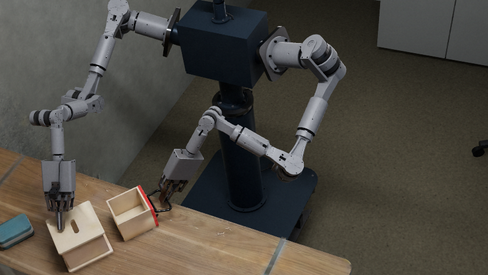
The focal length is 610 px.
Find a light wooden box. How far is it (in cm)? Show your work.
Location: (87, 238)
Endpoints: (56, 247), (101, 225)
Span in the image = √((101 - 56)² + (247 - 225)²) = 50 px
True span ≈ 14.9 cm
Distance from the camera = focal length · true span / span in the image = 610 · 14.9 / 50 = 181.8 cm
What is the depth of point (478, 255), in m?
2.712
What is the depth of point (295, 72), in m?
3.725
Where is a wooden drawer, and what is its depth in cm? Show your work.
Location: (136, 220)
Endpoints: (131, 189), (150, 229)
Span in the image = √((150 - 131)² + (229 - 189)²) = 44 px
True span ≈ 14.3 cm
Distance from the camera = focal length · true span / span in the image = 610 · 14.3 / 44 = 198.2 cm
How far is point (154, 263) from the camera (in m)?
1.883
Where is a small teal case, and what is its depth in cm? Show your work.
Location: (18, 225)
Endpoints: (7, 220), (19, 242)
Span in the image = √((19 - 7)² + (242 - 220)²) = 25 px
True span ≈ 8.3 cm
Distance from the camera = focal length · true span / span in the image = 610 · 8.3 / 25 = 202.5 cm
